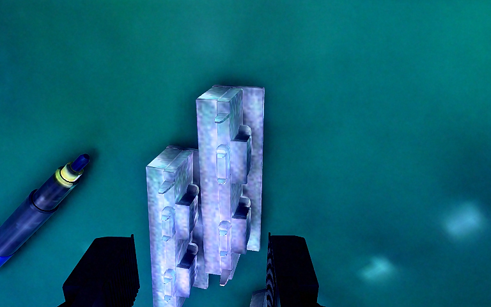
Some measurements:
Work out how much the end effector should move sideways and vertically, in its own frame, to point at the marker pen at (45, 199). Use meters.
Left 0.097 meters, down 0.036 meters
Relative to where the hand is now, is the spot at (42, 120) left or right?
Left
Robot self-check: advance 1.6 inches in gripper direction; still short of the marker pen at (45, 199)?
Yep
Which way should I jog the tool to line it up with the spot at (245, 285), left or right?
Right
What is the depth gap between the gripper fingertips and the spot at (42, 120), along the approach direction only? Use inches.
4.2 inches
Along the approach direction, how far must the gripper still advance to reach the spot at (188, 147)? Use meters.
0.090 meters
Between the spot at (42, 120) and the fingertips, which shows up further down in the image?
The fingertips
